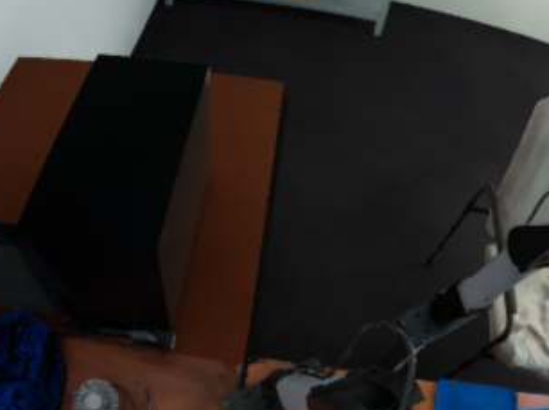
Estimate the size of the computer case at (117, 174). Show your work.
Real span ~ 53.6 cm
Edges: (85, 336), (141, 57)
Span in the image = sqrt((141 - 85)**2 + (336 - 57)**2) = 285 px
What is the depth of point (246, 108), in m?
1.31
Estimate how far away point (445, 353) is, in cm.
177.9
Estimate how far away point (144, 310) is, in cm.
91.7
